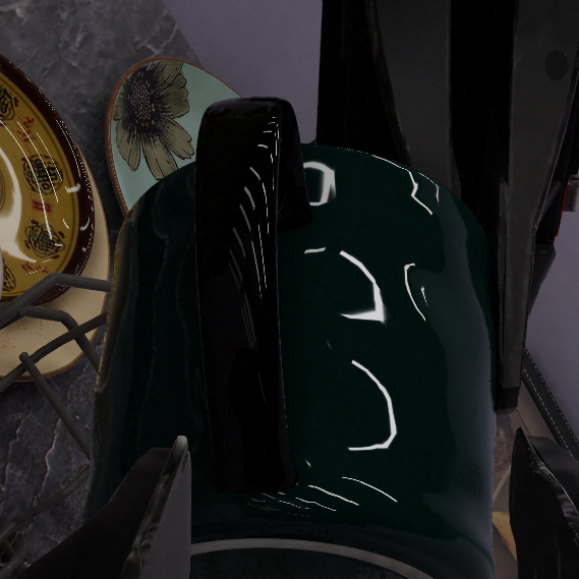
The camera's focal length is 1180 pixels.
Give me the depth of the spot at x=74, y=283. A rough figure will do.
Roughly 50 centimetres.
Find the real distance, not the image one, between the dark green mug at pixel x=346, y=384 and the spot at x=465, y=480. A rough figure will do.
Roughly 3 centimetres.
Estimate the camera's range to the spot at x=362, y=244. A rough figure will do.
Roughly 23 centimetres.
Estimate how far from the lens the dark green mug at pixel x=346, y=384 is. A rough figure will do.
Roughly 21 centimetres.
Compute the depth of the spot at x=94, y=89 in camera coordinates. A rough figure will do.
Roughly 73 centimetres.
